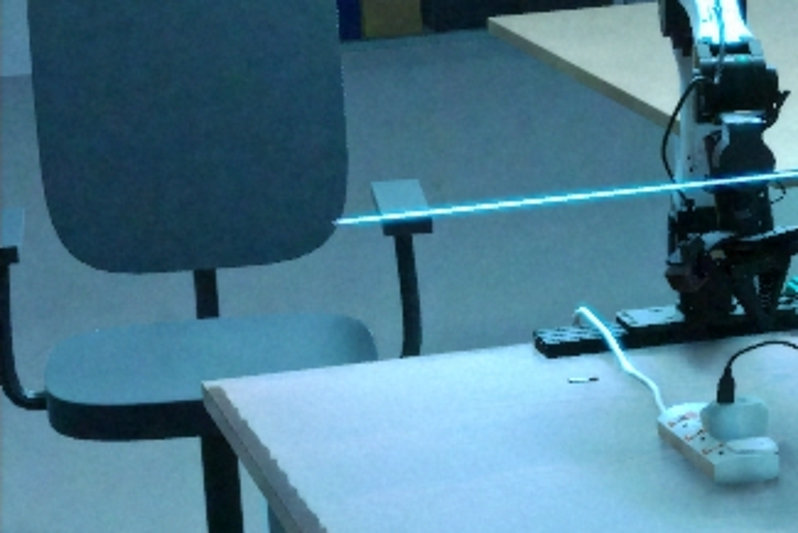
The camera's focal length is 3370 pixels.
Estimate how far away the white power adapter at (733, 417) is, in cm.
337.0
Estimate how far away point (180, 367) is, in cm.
488.7
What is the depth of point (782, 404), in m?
3.57
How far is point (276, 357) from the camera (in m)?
4.92
